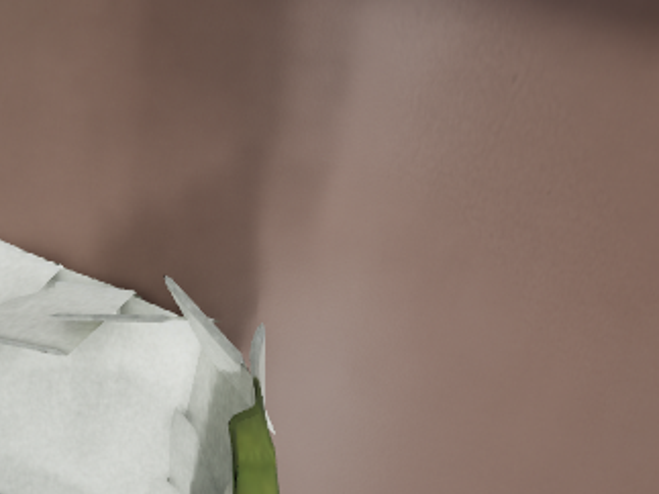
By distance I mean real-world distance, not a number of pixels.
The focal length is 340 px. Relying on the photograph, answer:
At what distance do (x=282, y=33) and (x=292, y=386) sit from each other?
259 mm

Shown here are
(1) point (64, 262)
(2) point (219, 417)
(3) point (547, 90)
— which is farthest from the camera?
(3) point (547, 90)

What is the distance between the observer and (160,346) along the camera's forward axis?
9.21 inches

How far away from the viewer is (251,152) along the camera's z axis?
245 mm

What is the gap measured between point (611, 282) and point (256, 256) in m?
0.256

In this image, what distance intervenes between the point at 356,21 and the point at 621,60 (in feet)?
0.572

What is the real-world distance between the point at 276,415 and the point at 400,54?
0.281 m

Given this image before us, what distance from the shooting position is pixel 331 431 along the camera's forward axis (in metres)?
0.280

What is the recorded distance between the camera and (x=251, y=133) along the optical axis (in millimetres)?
243

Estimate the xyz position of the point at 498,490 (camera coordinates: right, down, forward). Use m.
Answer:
(0.130, 0.200, 0.307)

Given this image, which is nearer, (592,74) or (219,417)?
(219,417)

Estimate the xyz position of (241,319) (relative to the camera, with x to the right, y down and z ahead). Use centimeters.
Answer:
(-7.2, 5.7, 25.6)

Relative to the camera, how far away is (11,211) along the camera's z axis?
0.720 feet

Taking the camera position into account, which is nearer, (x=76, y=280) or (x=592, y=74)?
(x=76, y=280)

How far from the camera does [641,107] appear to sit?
285 mm

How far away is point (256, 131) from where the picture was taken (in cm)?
24.4

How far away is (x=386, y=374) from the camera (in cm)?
28.1

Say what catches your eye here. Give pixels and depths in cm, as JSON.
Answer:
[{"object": "hooded sweatshirt", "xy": [141, 392], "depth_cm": 24.1}]
